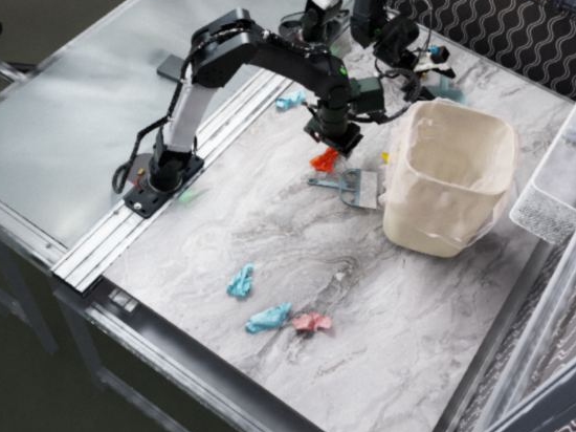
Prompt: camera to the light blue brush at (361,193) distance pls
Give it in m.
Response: The light blue brush at (361,193) sits about 1.48 metres away.

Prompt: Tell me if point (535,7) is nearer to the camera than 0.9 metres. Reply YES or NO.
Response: NO

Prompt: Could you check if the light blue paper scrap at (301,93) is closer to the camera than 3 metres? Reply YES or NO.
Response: YES

